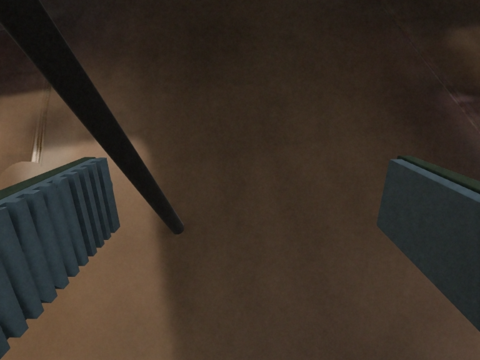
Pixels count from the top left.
Which way must you shift to be aligned with the spot at (53, 86): left or right? -> left
For the gripper to line up with the spot at (4, 17), what vertical move in the gripper frame is needed? Report lengths in cm. Leave out the unit. Use signs: + is up. -> +7.7
Figure out the distance from the fingertips to the spot at (165, 208). Report lengths in cm. Leave out the unit. -> 42.2
Is it a move to the right to line the TCP up with the spot at (4, 17)? -> Nope
tcp to the spot at (4, 17) along the approach axis, how far
Report lengths in cm. Leave out the unit. -> 12.2
If the end effector travels 10 centimetres straight along where it's pointed, does it stop short of the spot at (53, 86)? -> Yep
Along the gripper frame's vertical axis, how far is the spot at (53, 86) from where the gripper points? Report lengths in cm. Leave out the unit. Count up as positive. -> +3.3
